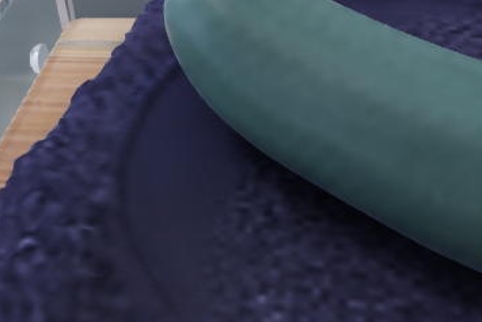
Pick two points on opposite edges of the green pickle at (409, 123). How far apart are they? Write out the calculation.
True size ≈ 2.3 cm
Opposite edges: (373, 217), (440, 46)
Apparent size = sqrt((440 - 373)^2 + (217 - 46)^2) = 184 px
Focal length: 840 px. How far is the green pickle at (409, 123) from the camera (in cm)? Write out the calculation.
Distance = focal length * true size / apparent size = 840 * 2.3 / 184 = 10.5 cm
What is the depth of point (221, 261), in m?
0.110
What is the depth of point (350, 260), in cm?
10.7
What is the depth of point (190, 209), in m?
0.118
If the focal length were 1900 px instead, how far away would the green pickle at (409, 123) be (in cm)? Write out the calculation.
Distance = focal length * true size / apparent size = 1900 * 2.3 / 184 = 23.8 cm
